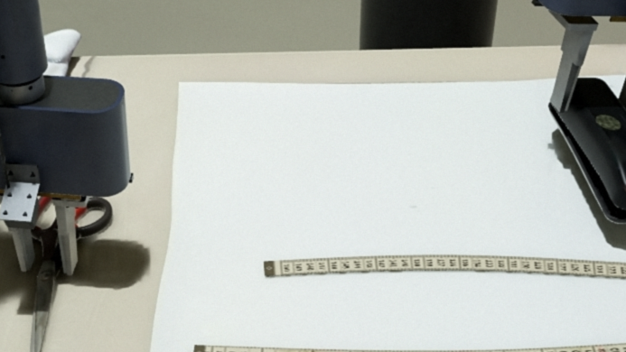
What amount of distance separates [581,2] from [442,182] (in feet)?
0.681

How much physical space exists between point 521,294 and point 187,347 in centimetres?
27.8

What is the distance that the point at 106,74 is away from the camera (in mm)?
1245

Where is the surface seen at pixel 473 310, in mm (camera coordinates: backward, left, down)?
(-1013, -130, 110)

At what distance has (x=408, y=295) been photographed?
3.362 feet

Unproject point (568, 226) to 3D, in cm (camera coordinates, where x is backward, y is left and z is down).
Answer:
(-108.4, -22.0, 4.4)

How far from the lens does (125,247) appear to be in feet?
3.500

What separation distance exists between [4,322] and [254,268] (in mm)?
215

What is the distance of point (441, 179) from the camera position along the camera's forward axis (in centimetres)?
112.7

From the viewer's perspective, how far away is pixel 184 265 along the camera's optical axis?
1049mm

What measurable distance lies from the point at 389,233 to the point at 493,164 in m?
0.131

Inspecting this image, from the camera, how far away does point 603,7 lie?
40.24 inches

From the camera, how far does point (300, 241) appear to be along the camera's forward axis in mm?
1070

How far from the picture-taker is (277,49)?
2612mm

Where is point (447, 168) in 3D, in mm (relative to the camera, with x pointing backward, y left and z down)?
(-1138, -122, -7)

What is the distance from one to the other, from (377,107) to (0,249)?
38.6 centimetres

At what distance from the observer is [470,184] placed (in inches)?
44.18
